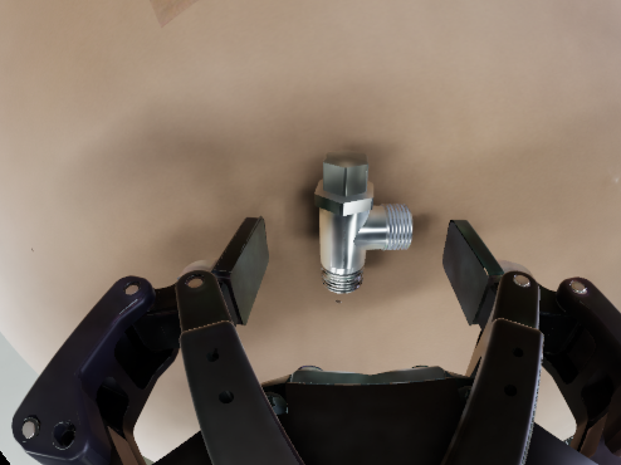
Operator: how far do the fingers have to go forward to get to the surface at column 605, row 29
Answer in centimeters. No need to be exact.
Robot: 1
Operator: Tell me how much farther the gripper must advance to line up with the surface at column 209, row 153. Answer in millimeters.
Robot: 8
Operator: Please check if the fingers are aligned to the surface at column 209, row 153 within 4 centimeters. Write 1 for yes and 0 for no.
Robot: 0
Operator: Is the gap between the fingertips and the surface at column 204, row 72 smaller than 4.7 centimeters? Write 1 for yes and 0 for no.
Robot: 0
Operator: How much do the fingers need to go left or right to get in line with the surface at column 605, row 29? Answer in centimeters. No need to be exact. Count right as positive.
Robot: 12
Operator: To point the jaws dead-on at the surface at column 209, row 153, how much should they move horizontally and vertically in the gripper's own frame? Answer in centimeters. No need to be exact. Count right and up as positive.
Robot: (-6, 3)
